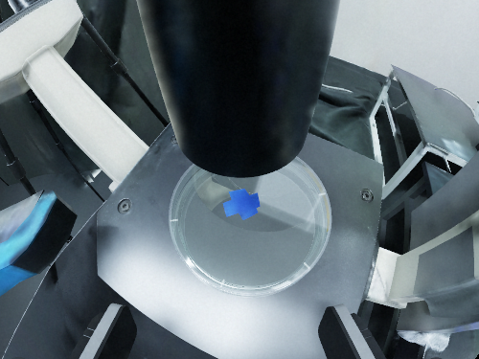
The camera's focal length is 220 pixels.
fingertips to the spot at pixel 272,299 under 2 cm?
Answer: No
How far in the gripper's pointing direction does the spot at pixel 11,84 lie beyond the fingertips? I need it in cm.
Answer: 5.6 cm
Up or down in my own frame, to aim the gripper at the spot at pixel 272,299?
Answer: Down
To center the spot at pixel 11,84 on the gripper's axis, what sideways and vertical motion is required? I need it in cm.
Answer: Left: 18.8 cm and up: 12.9 cm
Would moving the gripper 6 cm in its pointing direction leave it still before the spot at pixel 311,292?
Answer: No
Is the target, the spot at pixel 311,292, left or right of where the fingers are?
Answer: Right
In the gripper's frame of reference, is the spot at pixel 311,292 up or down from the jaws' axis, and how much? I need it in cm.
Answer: Down: 1.2 cm
